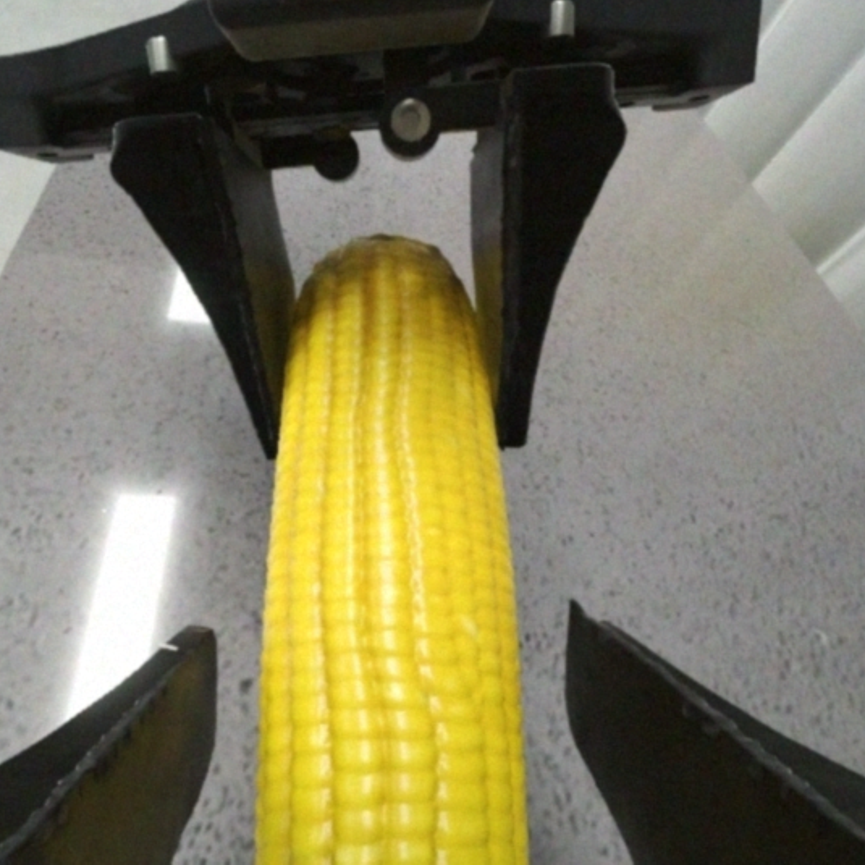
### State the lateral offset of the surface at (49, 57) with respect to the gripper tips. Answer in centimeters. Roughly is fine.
left 6

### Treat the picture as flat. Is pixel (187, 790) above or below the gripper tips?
below

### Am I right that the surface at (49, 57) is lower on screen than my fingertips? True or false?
false

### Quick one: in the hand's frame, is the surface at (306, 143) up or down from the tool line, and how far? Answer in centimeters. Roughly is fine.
up 10

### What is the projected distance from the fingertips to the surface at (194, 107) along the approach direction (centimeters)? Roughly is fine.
2

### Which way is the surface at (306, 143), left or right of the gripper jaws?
left

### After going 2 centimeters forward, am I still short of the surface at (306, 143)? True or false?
true

